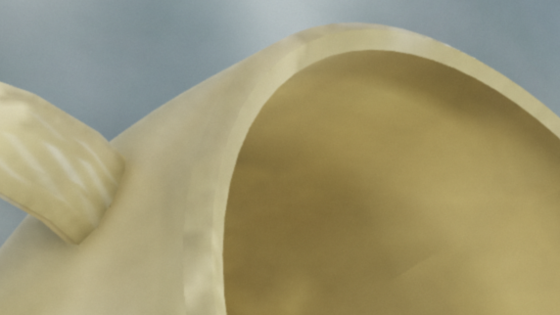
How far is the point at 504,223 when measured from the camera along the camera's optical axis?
14.6cm

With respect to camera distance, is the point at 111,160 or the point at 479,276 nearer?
the point at 111,160

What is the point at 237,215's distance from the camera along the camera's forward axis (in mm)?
158

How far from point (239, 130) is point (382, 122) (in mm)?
52

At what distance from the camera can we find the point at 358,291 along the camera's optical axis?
0.548 feet

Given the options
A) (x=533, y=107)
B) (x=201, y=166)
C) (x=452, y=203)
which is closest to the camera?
(x=201, y=166)

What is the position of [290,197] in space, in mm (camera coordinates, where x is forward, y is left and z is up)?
(155, -2, -7)

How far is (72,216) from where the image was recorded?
8.8 centimetres

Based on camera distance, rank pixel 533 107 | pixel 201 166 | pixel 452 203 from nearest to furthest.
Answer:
pixel 201 166 → pixel 533 107 → pixel 452 203

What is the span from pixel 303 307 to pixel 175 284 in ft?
0.32

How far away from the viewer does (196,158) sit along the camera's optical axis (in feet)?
0.28

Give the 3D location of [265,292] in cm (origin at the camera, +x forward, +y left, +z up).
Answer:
(16.9, 0.3, -2.5)

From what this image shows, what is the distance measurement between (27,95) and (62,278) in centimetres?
1.8

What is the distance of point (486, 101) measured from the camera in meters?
0.13

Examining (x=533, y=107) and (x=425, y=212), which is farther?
(x=425, y=212)

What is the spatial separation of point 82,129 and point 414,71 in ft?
0.16

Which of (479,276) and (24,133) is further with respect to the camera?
(479,276)

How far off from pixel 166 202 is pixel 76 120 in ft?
0.05

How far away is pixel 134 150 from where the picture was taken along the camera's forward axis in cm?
9.6

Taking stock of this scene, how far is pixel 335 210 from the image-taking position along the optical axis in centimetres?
15.7

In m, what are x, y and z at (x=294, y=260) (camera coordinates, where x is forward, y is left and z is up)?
(0.166, -0.003, -0.019)

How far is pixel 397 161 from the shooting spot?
0.476 feet
